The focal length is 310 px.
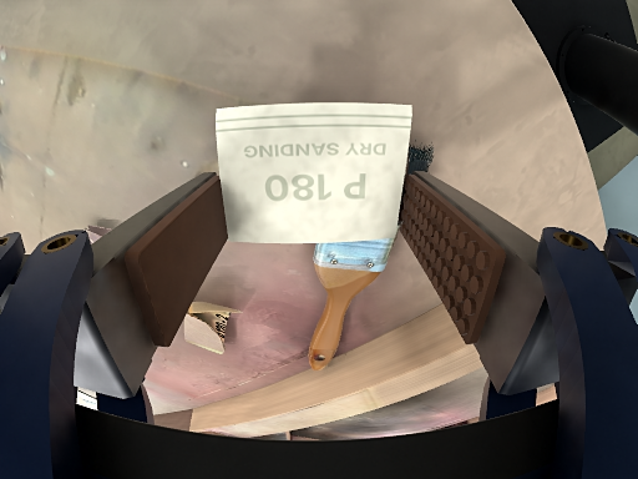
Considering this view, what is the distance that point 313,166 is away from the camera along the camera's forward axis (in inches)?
3.31

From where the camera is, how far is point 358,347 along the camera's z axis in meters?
0.232

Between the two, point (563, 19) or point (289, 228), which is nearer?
point (289, 228)

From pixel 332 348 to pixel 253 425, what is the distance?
16.7cm

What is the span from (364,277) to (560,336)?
139 mm

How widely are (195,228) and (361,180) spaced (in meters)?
0.047

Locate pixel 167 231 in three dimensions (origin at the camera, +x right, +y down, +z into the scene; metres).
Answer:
(-0.028, -0.002, 0.053)

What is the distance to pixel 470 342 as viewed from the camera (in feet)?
0.168

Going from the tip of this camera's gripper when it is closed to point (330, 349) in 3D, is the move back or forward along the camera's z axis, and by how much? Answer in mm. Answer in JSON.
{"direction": "forward", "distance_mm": 119}

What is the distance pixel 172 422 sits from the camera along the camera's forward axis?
40.1 cm

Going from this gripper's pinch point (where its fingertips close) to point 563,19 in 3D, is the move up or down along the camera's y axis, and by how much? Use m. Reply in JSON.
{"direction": "up", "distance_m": 0.445}

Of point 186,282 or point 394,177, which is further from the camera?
point 394,177

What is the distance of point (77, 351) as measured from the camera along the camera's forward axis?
0.035 m

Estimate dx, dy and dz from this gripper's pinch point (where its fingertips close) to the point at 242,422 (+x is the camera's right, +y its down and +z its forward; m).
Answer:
(-0.082, 0.211, 0.190)

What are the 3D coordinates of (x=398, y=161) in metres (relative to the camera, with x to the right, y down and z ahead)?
(0.023, -0.022, 0.085)

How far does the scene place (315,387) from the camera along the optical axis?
0.242 metres

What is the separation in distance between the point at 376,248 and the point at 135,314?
11.7cm

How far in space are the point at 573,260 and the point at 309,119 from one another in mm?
69

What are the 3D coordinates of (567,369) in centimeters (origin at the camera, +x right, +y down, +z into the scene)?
(2.0, 1.0, 1.8)

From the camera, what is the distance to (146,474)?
13mm

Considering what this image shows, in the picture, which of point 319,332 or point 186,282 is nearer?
point 186,282

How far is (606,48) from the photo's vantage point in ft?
1.057

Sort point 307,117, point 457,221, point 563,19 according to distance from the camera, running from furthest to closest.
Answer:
point 563,19
point 307,117
point 457,221

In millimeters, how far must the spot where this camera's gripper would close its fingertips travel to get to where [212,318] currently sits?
147

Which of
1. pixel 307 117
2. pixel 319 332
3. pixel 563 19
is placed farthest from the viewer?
pixel 563 19

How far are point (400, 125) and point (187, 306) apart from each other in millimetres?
71

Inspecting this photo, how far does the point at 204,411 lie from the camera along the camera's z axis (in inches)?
14.02
